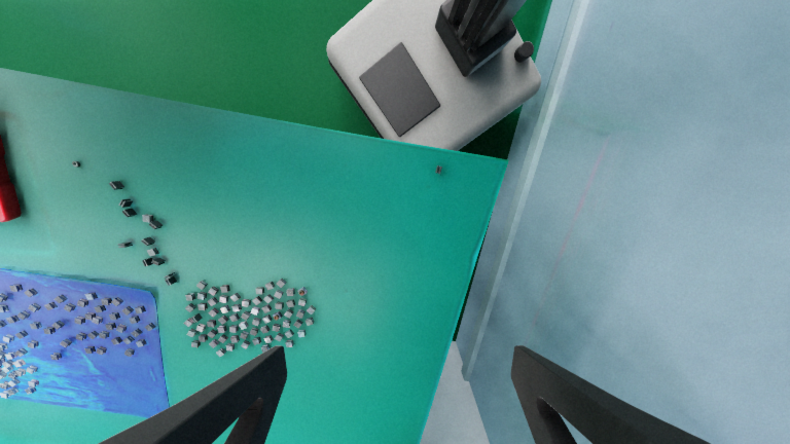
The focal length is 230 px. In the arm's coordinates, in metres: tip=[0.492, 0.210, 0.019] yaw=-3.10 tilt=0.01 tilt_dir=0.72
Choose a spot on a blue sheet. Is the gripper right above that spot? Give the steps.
Blue sheet: pixel (110, 380)
Spot straight below the gripper: (397, 250)
Gap right in the picture ≈ -0.281 m
Gap up in the picture ≈ -0.137 m
Picture right, in the arm's axes = (cos(yaw), sin(yaw)) = (cos(-3.10), sin(-3.10)) = (-0.999, -0.042)
Picture up, in the arm's axes = (-sin(yaw), cos(yaw)) = (0.042, -0.999)
Move = gap right × picture right + gap up × picture up = -0.281 × (-0.999, -0.042) + (-0.137) × (0.042, -0.999) = (0.275, 0.149) m
Goal = tip + move = (0.492, 0.210) + (0.275, 0.149) = (0.767, 0.359) m
Distance to move = √(0.275² + 0.149²) = 0.313 m
Lined up (within 0.02 m)? 0.313 ≥ 0.02, so no
